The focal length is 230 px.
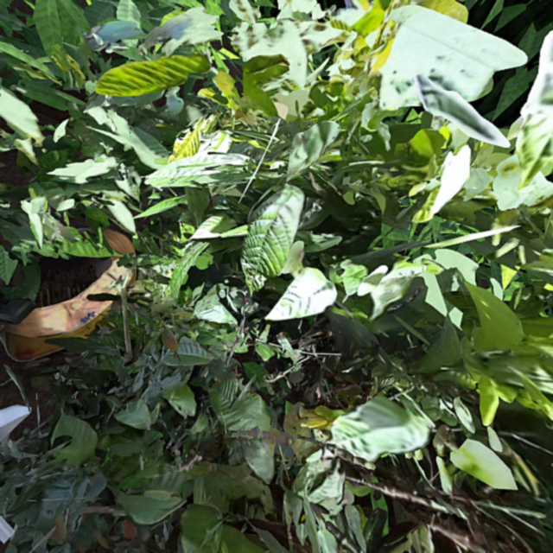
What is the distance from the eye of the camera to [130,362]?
0.495m

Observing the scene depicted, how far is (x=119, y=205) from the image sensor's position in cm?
67.7

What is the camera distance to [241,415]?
0.430 meters

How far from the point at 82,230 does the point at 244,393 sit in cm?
91.4

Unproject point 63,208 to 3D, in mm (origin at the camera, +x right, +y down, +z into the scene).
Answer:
(-477, -152, 517)

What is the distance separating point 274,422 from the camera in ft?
1.712

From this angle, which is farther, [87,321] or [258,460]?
[87,321]

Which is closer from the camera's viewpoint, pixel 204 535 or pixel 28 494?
pixel 204 535

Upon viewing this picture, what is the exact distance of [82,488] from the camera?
37.6cm

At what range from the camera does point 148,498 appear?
15.67 inches

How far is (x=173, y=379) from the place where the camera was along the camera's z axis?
0.555 metres

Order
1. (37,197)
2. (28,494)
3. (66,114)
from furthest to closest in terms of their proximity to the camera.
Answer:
(66,114)
(37,197)
(28,494)

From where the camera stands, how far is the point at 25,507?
340 mm

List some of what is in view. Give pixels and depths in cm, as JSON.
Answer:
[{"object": "leaf", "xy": [188, 231], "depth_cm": 45.9}]

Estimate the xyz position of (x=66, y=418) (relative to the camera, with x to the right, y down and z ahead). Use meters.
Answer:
(-0.366, 0.248, 0.403)

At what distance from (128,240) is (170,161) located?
62.7cm

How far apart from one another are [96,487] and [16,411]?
54.0 cm

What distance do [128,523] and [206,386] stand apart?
543mm
